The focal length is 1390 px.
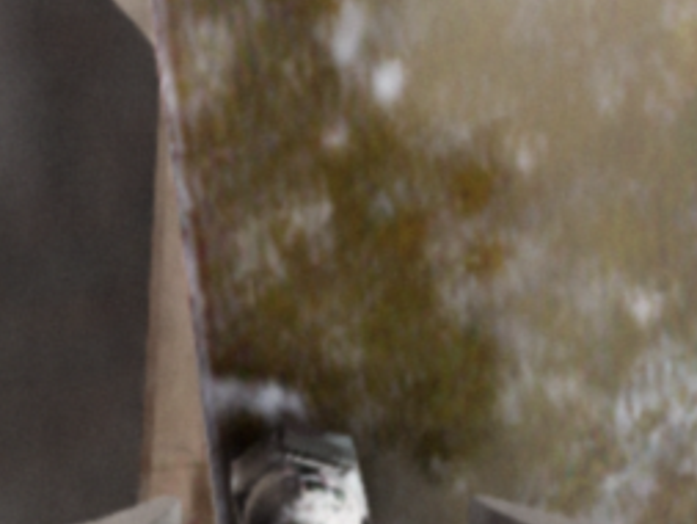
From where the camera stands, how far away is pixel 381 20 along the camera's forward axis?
19.1cm

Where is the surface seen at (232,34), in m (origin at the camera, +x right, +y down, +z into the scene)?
(-0.016, -0.031, 0.190)

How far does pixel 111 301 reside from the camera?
1034 millimetres

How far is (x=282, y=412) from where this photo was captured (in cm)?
20.6

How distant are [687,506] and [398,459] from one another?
0.045 m

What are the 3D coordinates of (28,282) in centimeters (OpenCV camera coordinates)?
(-23.9, 1.5, 102.5)

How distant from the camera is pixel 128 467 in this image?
3.523 ft

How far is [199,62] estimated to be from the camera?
19.0cm

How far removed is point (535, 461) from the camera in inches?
8.32

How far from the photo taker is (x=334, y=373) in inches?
8.07

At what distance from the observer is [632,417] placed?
21.0cm

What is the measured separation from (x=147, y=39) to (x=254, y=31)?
0.811m

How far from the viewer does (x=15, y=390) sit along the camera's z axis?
1.049 meters

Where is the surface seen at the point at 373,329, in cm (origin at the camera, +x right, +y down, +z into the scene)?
(0.4, 1.0, 20.3)
